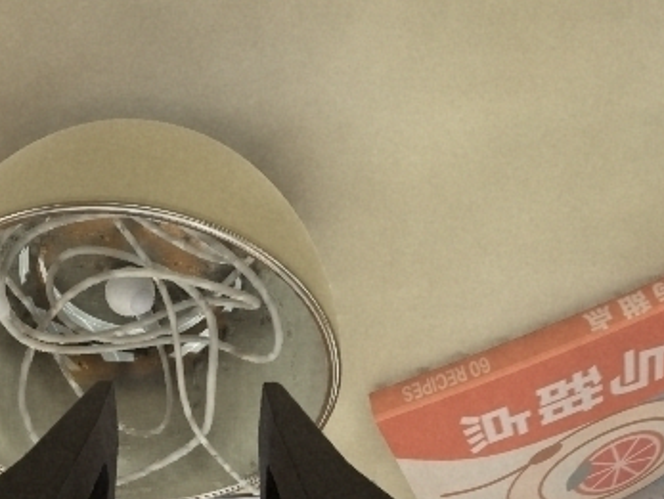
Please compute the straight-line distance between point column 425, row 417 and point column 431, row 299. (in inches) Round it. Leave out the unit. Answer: 2
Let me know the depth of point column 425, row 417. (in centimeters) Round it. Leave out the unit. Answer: 25
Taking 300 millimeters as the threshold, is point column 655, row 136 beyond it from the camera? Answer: no
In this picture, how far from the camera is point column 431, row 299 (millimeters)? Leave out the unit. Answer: 232
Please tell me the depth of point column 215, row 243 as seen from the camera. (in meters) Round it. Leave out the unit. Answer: 0.17
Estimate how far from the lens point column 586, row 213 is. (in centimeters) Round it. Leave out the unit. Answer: 22
